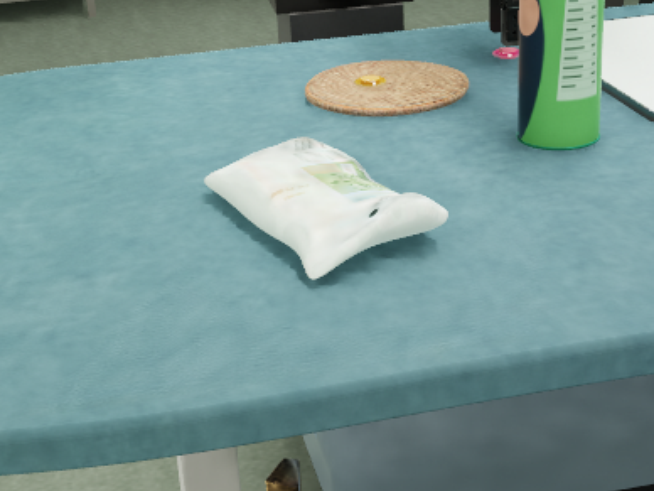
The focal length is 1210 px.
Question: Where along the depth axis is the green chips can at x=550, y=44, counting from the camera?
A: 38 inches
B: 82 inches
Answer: A: 38 inches

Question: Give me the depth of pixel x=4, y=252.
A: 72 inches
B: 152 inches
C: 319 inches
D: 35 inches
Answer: D: 35 inches

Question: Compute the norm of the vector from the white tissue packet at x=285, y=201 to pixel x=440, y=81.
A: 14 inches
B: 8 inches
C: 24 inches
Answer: A: 14 inches

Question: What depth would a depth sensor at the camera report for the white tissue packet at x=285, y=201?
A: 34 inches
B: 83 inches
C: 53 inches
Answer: A: 34 inches

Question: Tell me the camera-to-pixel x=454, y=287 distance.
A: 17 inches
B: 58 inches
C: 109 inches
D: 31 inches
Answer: D: 31 inches

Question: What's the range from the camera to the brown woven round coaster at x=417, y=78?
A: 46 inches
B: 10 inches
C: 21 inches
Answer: A: 46 inches

